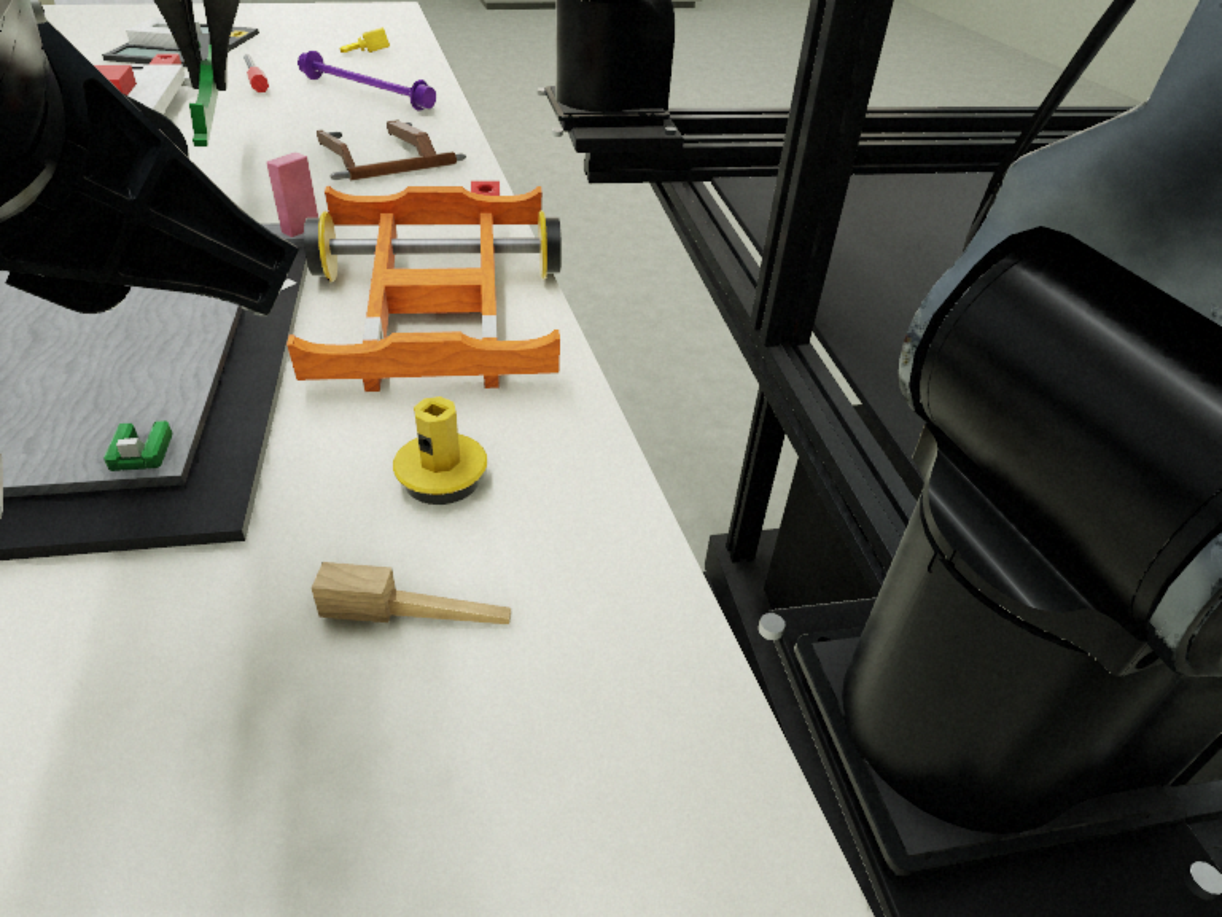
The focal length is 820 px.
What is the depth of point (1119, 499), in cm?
15.4
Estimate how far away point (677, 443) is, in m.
1.617
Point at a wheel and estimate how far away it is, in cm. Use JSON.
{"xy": [449, 478], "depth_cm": 37.6}
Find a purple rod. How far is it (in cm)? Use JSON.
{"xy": [419, 93], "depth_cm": 77.1}
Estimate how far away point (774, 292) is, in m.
0.488
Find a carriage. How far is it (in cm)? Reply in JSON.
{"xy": [443, 199], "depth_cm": 53.3}
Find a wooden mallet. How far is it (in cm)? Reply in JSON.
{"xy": [334, 583], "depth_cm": 31.8}
